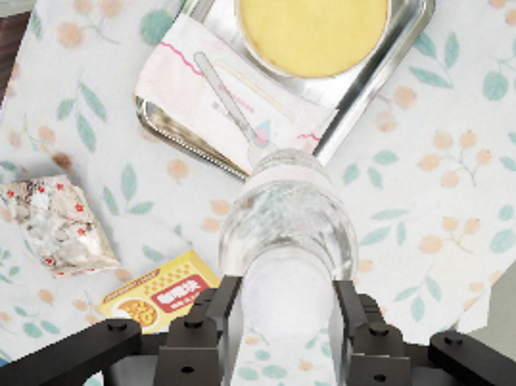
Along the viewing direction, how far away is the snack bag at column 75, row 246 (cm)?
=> 44.5
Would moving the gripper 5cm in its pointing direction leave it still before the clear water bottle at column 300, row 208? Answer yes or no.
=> no
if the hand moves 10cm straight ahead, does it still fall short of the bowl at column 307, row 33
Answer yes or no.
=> yes
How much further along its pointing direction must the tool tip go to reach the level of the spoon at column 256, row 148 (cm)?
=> 24.3
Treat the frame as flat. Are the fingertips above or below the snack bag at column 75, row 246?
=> below
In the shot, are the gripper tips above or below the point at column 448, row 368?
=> above
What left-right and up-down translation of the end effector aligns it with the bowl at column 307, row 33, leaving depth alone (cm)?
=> right: 1.2; up: 12.9
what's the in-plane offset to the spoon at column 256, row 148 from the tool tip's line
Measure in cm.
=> left: 3.0; up: 3.8
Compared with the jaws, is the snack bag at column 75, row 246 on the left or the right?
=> left
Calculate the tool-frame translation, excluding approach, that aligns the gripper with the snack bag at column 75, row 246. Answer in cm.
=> left: 23.3; down: 6.9
